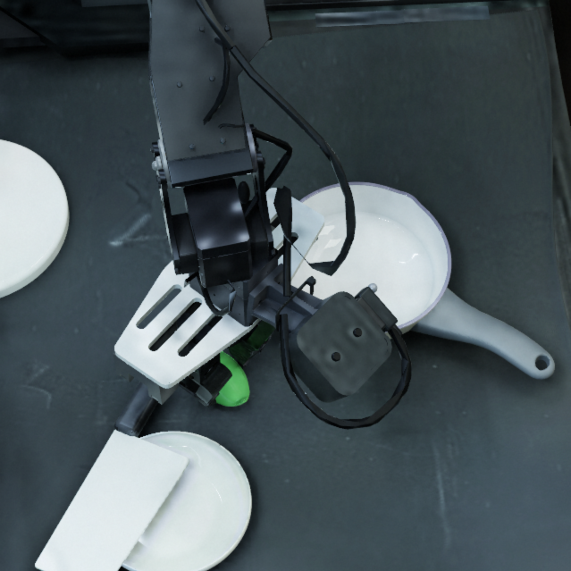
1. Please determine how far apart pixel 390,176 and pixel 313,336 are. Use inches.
11.2 in
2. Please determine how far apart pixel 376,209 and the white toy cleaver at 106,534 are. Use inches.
11.7 in
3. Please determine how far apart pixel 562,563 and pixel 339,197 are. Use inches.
11.4 in
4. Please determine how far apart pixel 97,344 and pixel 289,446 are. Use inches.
5.8 in
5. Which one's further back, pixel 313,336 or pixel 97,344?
pixel 97,344
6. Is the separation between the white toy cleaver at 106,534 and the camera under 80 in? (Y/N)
Y
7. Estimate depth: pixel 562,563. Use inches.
37.9 in
